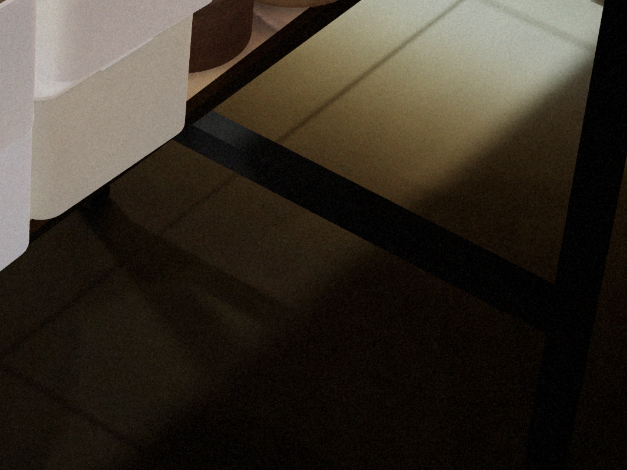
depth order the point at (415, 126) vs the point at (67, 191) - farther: The point at (415, 126).
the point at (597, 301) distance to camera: 1.91 metres.
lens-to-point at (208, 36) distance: 1.16 metres.
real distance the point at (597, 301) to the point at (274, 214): 0.45 metres.
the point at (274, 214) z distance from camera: 2.25 metres.
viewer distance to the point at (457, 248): 1.96 metres.
